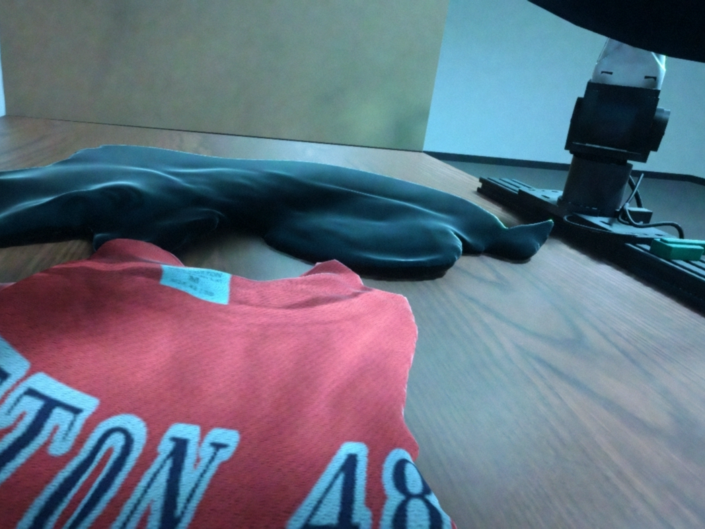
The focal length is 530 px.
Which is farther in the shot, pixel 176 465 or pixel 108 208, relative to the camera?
pixel 108 208

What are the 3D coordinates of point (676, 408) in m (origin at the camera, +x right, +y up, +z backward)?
(0.178, -0.079, -0.300)

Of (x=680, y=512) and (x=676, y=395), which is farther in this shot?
(x=676, y=395)

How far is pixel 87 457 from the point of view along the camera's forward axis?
142 millimetres

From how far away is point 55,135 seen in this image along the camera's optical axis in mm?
810

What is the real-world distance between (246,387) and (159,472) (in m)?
0.043

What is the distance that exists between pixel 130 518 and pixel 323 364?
0.088 metres

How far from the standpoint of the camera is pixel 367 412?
0.602 ft

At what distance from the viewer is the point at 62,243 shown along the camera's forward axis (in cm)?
40.3

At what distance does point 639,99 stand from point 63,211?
0.536 m

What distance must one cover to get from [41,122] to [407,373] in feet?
3.067

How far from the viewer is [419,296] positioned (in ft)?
1.310

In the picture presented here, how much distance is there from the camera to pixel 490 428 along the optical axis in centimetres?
25.8

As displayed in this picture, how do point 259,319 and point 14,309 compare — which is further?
point 259,319

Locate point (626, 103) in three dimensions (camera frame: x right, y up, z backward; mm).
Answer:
(272, 160, -542)

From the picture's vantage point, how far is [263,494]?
14.3cm

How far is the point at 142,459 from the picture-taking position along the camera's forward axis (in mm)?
146
